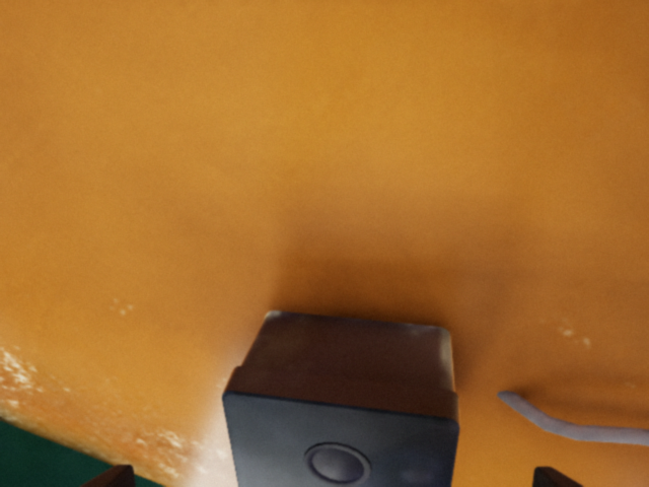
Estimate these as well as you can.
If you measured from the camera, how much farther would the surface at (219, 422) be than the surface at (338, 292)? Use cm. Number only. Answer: 3.8
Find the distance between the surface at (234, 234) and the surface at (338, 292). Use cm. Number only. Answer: 3.0
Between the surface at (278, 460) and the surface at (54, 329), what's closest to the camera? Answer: surface at (278, 460)
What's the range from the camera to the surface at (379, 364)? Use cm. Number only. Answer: 13.6
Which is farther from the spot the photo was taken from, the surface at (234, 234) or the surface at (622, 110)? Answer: surface at (234, 234)
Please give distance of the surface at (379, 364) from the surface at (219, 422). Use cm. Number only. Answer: 7.3
